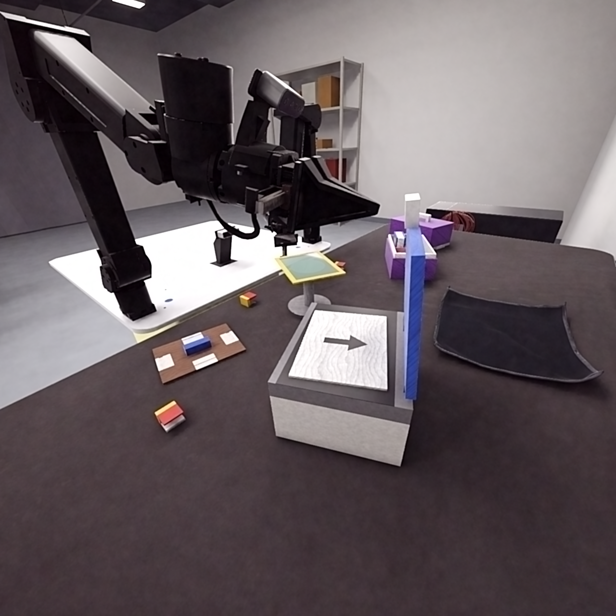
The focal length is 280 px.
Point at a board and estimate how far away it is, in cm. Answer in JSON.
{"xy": [180, 354], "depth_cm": 49.3}
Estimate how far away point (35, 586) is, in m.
0.24
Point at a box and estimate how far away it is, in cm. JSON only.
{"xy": [308, 419], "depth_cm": 31.6}
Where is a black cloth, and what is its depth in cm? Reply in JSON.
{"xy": [539, 347], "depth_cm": 47.1}
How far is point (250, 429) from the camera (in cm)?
36.2
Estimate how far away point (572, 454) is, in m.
0.32
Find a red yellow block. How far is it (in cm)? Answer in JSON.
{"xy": [168, 417], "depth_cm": 36.1}
